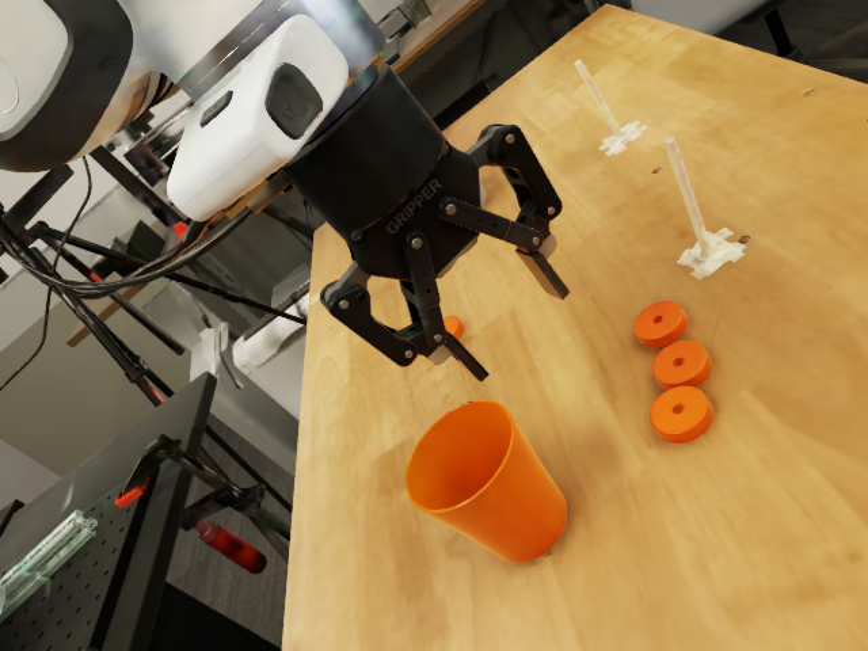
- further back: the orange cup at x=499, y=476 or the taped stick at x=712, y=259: the taped stick
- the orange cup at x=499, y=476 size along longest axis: 10 cm
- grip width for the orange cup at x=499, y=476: 7 cm
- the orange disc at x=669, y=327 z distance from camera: 46 cm
